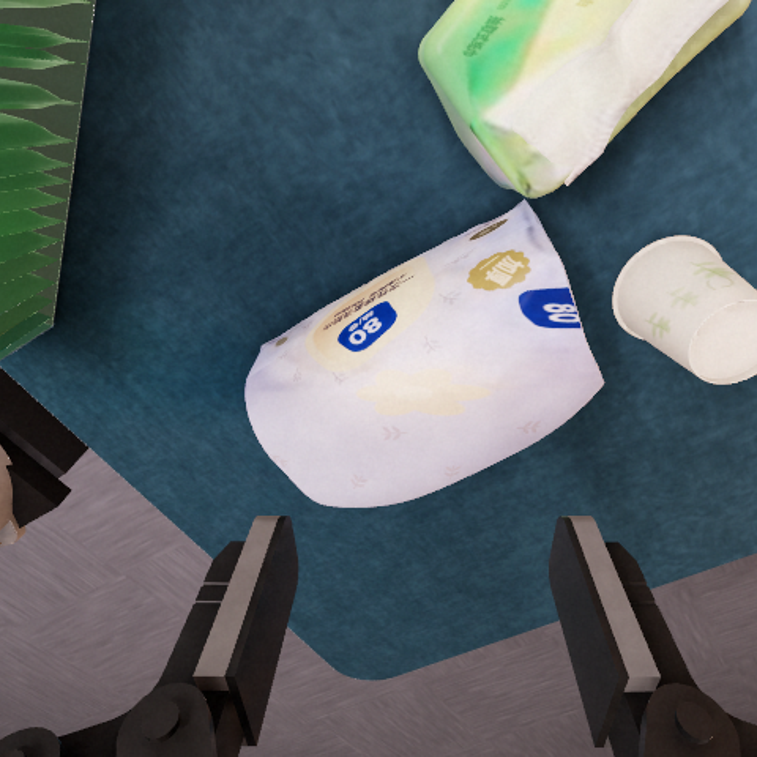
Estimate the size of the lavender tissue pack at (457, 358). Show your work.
Physical size ≈ 19.2 cm
Edge pixels: (271, 457), (573, 297)
Apparent size = √((573 − 271)² + (457 − 297)²) = 342 px
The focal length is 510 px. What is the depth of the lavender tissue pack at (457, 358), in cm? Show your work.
Distance = focal length × physical size / apparent size = 510 × 19.2 / 342 = 28.6 cm
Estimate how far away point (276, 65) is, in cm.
28.0
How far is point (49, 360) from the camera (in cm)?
36.7
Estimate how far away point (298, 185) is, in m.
0.311
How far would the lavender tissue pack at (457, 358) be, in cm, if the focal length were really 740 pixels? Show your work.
Distance = focal length × physical size / apparent size = 740 × 19.2 / 342 = 41.5 cm
